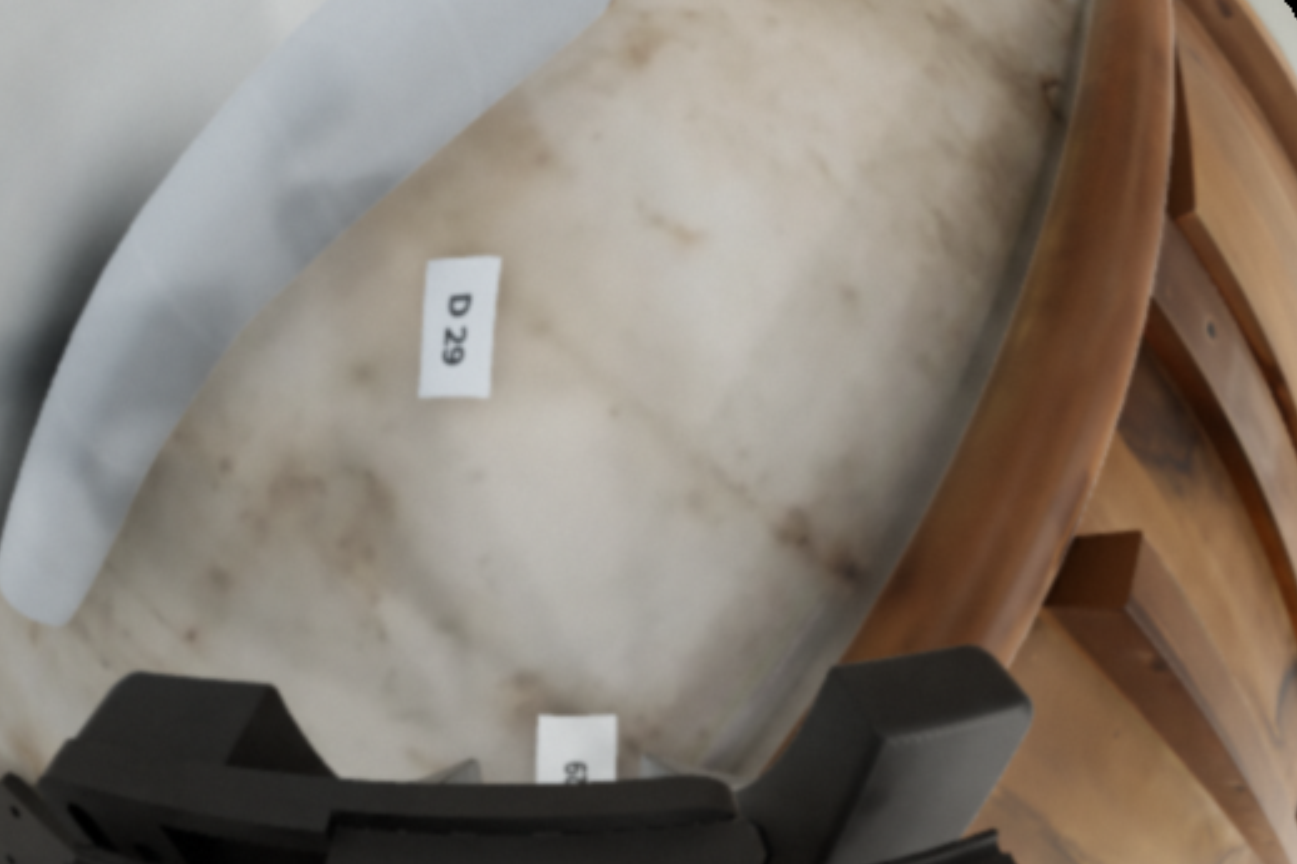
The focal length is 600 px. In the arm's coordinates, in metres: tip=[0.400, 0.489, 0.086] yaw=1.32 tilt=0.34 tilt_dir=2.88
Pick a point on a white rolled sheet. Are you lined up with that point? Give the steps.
White rolled sheet: at (111, 98)
Going straight down, the gripper lands at: (559, 756)
Gap right in the picture ≈ -0.107 m
Gap up in the picture ≈ 0.181 m
Picture right, in the arm's axes = (cos(yaw), sin(yaw)) = (cos(1.32), sin(1.32)) = (0.248, 0.969)
Picture up, in the arm's axes = (-sin(yaw), cos(yaw)) = (-0.969, 0.248)
Move = gap right × picture right + gap up × picture up = -0.107 × (0.248, 0.969) + 0.181 × (-0.969, 0.248) = (-0.202, -0.059) m
New position = tip + move = (0.400, 0.489) + (-0.202, -0.059) = (0.198, 0.430) m
Distance to move = √((-0.202)² + (-0.059)²) = 0.210 m
Lined up (within 0.02 m)? 0.210 ≥ 0.02, so no
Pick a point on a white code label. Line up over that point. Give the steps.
White code label: at (454, 339)
Going straight down, the gripper lands at: (559, 756)
Gap right in the picture ≈ -0.023 m
Gap up in the picture ≈ 0.114 m
Picture right, in the arm's axes = (cos(yaw), sin(yaw)) = (cos(1.32), sin(1.32)) = (0.248, 0.969)
Picture up, in the arm's axes = (-sin(yaw), cos(yaw)) = (-0.969, 0.248)
Move = gap right × picture right + gap up × picture up = -0.023 × (0.248, 0.969) + 0.114 × (-0.969, 0.248) = (-0.116, 0.006) m
New position = tip + move = (0.400, 0.489) + (-0.116, 0.006) = (0.284, 0.495) m
Distance to move = √((-0.116)² + 0.006²) = 0.116 m
Lined up to begin with (within 0.02 m)? 0.116 ≥ 0.02, so no
